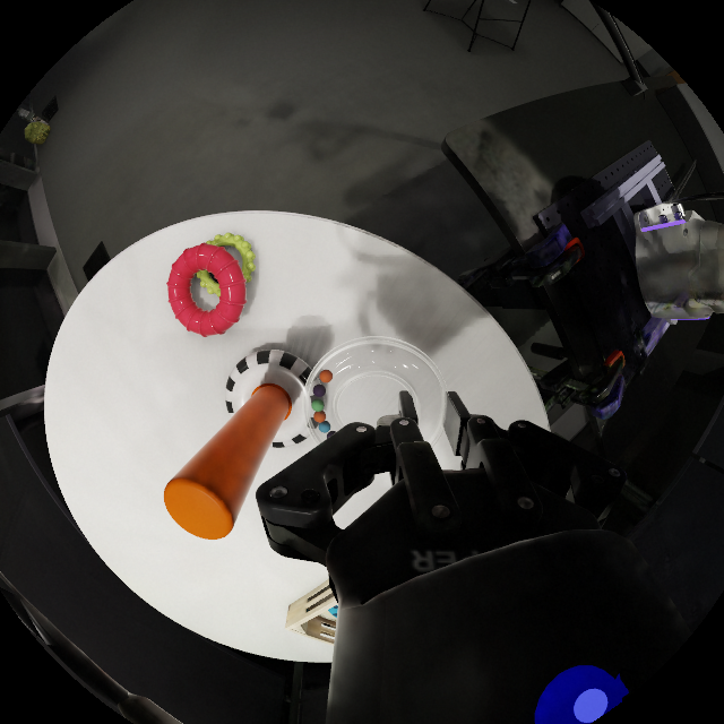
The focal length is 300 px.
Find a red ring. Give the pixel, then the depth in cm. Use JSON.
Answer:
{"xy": [213, 319], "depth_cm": 25.8}

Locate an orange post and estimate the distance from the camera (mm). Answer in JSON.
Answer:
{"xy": [233, 458], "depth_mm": 148}

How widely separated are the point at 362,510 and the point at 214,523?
25.8cm

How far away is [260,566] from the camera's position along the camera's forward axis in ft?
1.18

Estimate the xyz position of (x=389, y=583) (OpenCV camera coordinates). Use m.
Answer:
(0.006, 0.050, 0.054)

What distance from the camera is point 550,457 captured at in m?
0.10

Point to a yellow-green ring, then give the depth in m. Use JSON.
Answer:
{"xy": [225, 241], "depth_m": 0.262}

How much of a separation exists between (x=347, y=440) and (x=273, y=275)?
22.5 centimetres

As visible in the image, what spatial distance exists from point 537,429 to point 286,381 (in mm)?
223

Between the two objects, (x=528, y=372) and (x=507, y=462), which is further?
(x=528, y=372)

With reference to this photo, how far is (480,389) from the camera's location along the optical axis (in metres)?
0.31

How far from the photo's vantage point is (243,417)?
0.20 metres

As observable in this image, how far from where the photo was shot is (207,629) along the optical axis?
41.2 centimetres

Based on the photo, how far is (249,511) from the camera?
33.7 cm

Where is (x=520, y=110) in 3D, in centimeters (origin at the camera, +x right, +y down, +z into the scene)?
(23.1, -36.6, 27.3)

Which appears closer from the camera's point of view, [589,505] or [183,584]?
[589,505]

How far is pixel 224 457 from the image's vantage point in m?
0.14

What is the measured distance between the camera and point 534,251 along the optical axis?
10.45 inches

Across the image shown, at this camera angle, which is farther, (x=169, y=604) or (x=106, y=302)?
(x=169, y=604)
